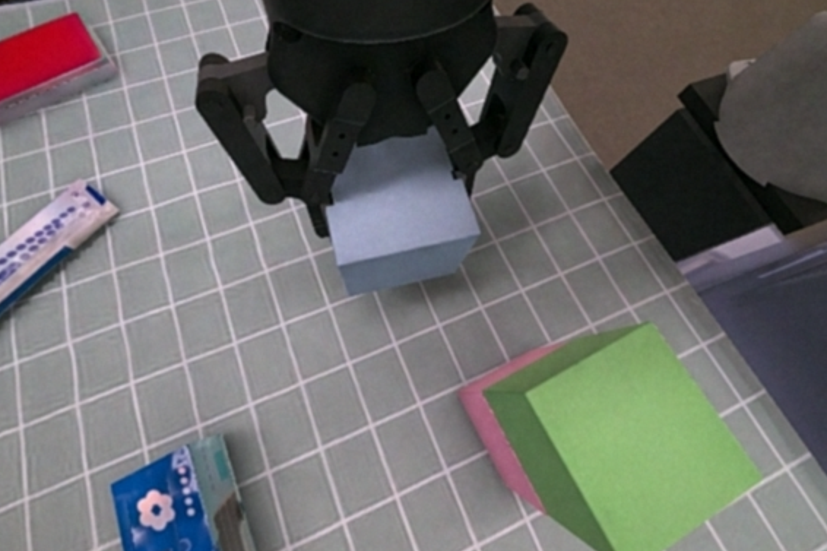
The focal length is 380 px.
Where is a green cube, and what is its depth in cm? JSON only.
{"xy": [665, 453], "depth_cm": 15.4}
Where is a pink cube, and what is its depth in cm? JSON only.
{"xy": [513, 468], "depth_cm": 22.8}
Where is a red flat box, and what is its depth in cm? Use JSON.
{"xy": [28, 60], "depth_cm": 36.4}
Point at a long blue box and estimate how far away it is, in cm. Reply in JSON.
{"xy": [187, 513], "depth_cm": 21.3}
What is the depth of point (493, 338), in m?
0.306
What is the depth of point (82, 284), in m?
0.312
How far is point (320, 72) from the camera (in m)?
0.129
